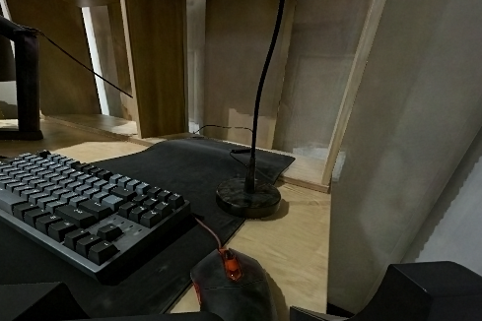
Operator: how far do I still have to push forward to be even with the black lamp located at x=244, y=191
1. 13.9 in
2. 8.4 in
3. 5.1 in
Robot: 2.
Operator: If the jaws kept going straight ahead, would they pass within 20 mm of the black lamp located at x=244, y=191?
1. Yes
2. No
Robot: 2.
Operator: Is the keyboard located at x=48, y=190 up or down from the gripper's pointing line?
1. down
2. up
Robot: 2.
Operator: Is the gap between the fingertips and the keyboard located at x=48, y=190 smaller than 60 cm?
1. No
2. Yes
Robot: 2.
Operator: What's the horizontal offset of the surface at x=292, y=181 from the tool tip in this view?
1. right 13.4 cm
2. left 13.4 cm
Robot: 1.
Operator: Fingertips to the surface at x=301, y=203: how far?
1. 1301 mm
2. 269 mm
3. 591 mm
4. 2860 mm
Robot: 2.
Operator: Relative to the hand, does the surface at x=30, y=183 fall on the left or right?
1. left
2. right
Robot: 1.
